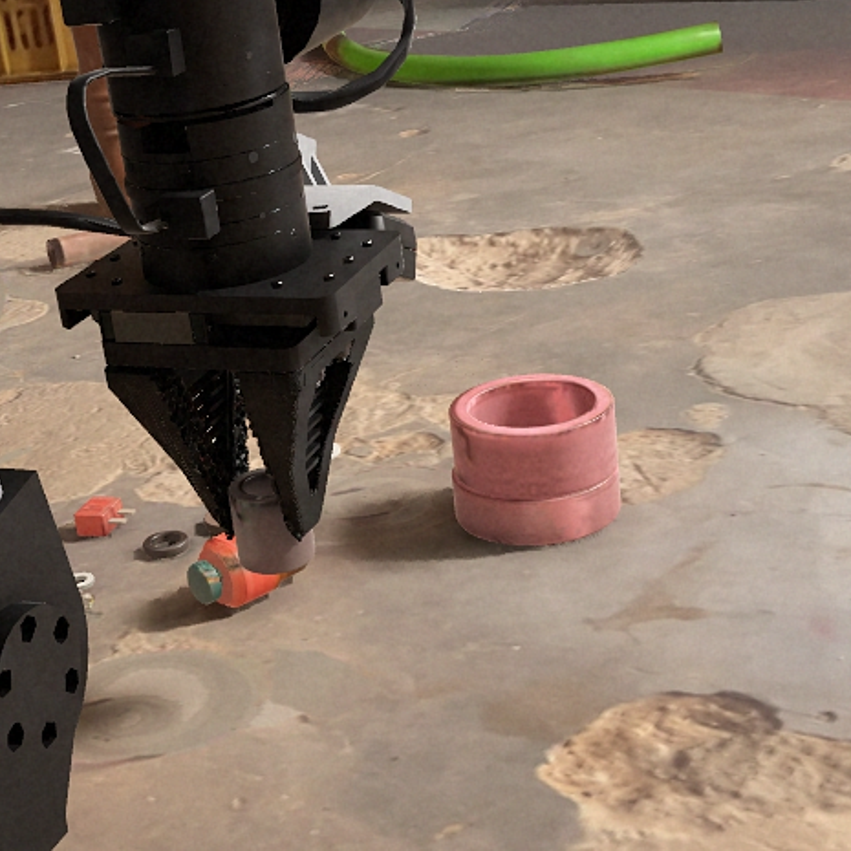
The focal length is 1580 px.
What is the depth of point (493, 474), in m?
0.655
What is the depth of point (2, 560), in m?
0.353
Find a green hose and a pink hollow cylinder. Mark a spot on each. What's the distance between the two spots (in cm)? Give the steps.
Green hose: pixel (575, 66), depth ≈ 160.6 cm
Pink hollow cylinder: pixel (511, 454), depth ≈ 64.8 cm
Offset in the image plane ≈ 37.1 cm
Depth offset = 160.6 − 64.8 = 95.8 cm
Distance = √(offset in the image plane² + depth offset²) = √(37.1² + 95.8²) = 102.7 cm
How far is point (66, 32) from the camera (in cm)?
210.3
